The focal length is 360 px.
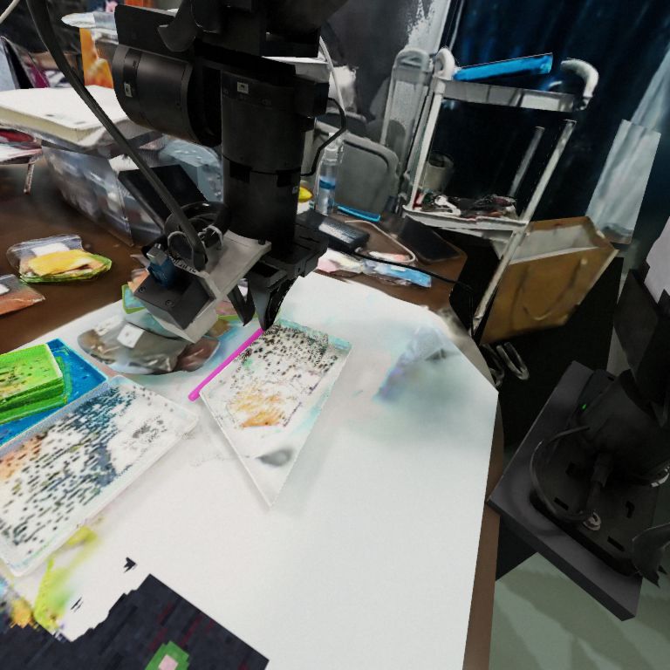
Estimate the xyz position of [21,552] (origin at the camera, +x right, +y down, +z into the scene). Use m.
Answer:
(-0.171, 0.119, 0.197)

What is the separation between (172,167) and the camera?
17.88 inches

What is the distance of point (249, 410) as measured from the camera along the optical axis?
288 millimetres

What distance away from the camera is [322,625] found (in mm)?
192

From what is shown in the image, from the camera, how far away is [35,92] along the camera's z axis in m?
0.42

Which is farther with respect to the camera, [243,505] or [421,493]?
[421,493]

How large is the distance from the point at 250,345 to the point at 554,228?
70.0 cm

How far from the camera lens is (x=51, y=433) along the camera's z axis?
251 mm

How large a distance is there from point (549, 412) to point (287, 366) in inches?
9.51

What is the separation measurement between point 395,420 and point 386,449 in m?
0.03

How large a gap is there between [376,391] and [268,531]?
0.15m

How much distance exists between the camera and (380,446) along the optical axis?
0.28 metres

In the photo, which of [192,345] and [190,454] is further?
[192,345]

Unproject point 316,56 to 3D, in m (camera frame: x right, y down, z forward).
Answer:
(-0.013, -0.190, 0.245)

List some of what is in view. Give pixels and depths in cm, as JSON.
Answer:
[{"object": "blue tray", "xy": [85, 381], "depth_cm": 28.8}, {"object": "white tray", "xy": [86, 472], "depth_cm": 23.4}, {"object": "white pink packet", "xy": [345, 263], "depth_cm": 48.6}, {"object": "brown container", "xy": [562, 259], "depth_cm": 70.4}, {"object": "yellow packet", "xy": [25, 256], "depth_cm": 39.1}]

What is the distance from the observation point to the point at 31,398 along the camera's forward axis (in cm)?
26.8

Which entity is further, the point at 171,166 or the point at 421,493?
the point at 171,166

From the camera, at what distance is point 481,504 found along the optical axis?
257 millimetres
